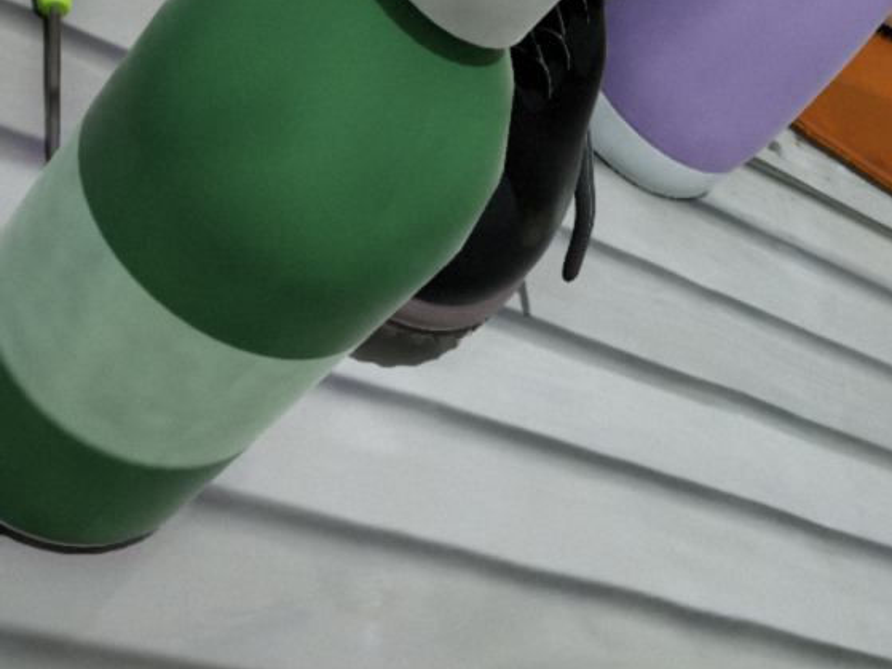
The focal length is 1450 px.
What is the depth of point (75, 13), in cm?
37.5
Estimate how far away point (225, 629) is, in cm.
30.3
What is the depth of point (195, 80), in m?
0.217
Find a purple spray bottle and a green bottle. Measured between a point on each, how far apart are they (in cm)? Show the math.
Purple spray bottle: pixel (758, 29), depth ~ 45.4 cm
Green bottle: pixel (318, 190), depth ~ 21.6 cm
Difference across the image ~ 12.4 cm
Depth difference = 45.4 - 21.6 = 23.8 cm
Total distance = sqrt(difference across the image**2 + depth difference**2) = sqrt(12.4**2 + 23.8**2) = 26.8 cm
